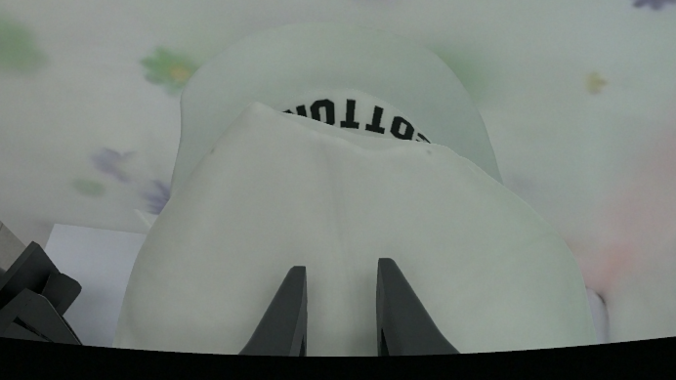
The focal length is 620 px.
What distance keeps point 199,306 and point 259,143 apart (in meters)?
0.04

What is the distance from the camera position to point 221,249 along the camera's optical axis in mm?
158

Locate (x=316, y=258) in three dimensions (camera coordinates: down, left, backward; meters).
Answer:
(0.017, 0.005, -0.158)

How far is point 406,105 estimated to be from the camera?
0.923 feet

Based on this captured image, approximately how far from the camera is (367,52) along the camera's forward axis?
30.6 cm

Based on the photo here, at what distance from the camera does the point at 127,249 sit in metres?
0.66

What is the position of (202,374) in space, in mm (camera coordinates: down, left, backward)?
(6, 4, -20)

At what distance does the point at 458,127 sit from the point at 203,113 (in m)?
0.12

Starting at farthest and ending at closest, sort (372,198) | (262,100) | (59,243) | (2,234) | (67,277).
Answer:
(2,234), (59,243), (67,277), (262,100), (372,198)

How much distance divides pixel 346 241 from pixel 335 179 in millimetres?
16

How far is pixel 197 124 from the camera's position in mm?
299

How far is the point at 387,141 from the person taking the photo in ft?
0.56

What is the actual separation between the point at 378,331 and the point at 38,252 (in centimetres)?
39.4

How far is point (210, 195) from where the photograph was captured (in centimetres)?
16.0

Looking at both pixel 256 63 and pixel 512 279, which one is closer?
pixel 512 279

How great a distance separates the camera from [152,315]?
0.527 ft

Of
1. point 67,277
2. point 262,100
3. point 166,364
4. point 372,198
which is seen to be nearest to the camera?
point 166,364

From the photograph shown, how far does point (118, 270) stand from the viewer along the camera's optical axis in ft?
2.13

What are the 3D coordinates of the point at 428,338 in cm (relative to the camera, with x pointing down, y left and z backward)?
(2.4, -1.5, -10.1)

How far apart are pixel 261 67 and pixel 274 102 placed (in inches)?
1.52

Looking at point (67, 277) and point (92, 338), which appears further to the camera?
point (92, 338)
